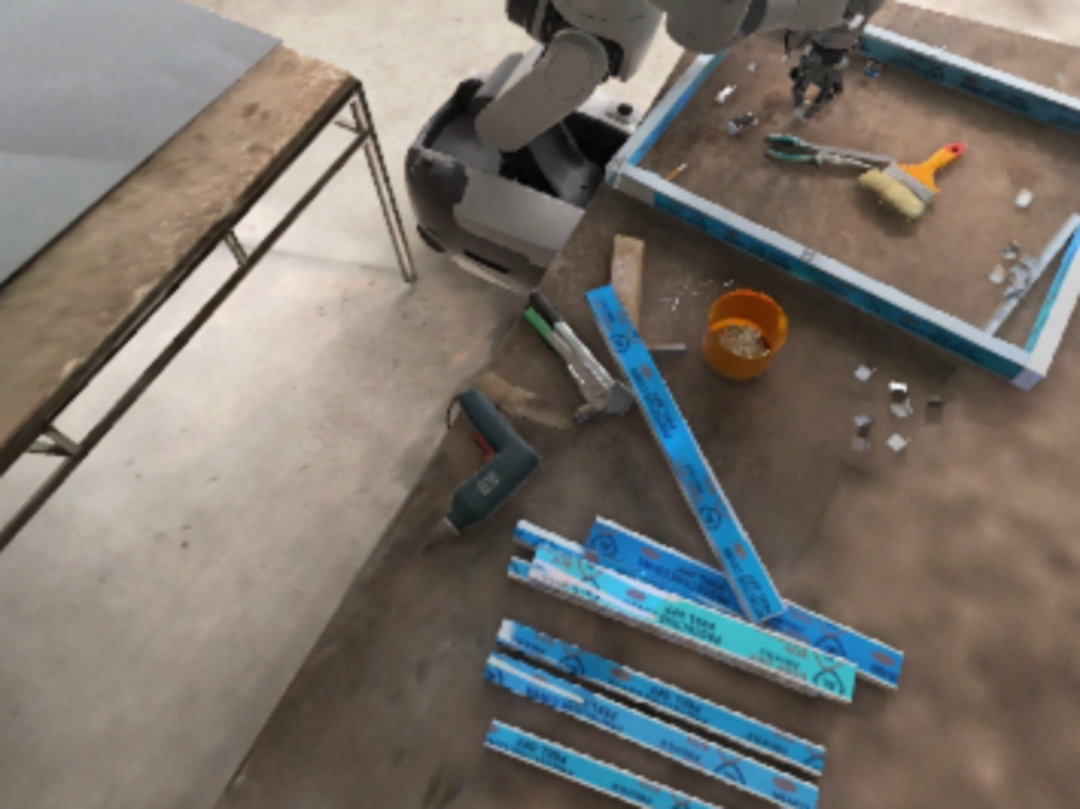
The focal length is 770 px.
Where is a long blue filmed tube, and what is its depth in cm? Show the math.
Location: (676, 439)
Opposite edges: (598, 289), (769, 617)
Apparent size = √((769 - 598)² + (617 - 289)²) = 370 px
Real size ≈ 53.6 cm
Depth = focal length × real size / apparent size = 770 × 53.6 / 370 = 111.5 cm
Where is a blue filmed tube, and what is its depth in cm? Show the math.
Location: (704, 710)
Opposite edges: (499, 629), (824, 763)
Apparent size = √((824 - 499)² + (763 - 629)²) = 352 px
Real size ≈ 42.3 cm
Depth = focal length × real size / apparent size = 770 × 42.3 / 352 = 92.5 cm
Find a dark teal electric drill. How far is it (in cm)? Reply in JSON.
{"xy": [463, 512], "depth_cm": 109.0}
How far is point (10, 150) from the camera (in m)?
1.603
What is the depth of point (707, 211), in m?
1.335
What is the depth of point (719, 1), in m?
1.007
